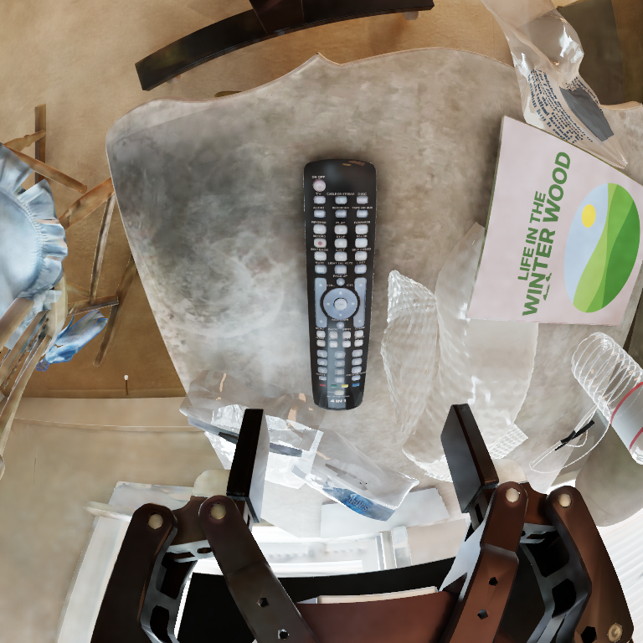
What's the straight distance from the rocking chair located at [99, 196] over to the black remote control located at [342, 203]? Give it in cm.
In the real scene, the rocking chair located at [99, 196] and the black remote control located at [342, 203] are separated by 52.5 cm, point to point.
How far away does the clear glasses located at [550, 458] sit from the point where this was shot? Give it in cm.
The distance between the lens and the clear glasses located at [550, 458] is 39.0 cm.
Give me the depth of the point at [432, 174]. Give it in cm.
In this image, the depth of the point at [432, 174] is roughly 21.8 cm.
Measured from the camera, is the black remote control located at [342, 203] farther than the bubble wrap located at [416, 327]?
no
